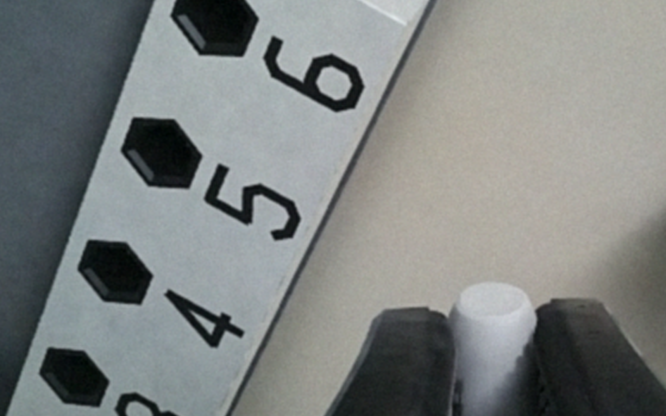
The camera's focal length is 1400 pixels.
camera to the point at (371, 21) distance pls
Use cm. approx. 19.0 cm
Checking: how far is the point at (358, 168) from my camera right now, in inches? approx. 9.0 in
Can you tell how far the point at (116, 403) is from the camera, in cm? approx. 24.6 cm
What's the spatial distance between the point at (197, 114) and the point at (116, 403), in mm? approx. 62 mm
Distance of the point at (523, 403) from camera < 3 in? no
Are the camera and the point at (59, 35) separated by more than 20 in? no
